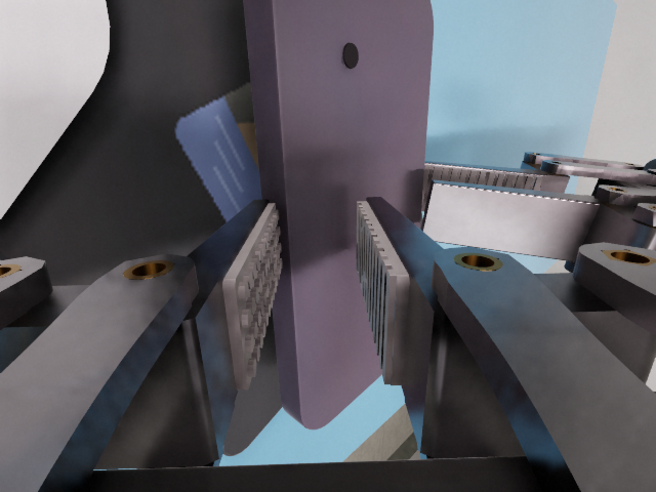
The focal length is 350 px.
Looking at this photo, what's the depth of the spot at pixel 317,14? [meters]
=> about 0.095 m
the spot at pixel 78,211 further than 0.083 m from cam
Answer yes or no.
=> yes
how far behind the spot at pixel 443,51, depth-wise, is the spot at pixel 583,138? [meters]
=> about 0.327 m
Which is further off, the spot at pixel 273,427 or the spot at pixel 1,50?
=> the spot at pixel 273,427
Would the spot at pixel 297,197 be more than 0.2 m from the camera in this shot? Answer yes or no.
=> no
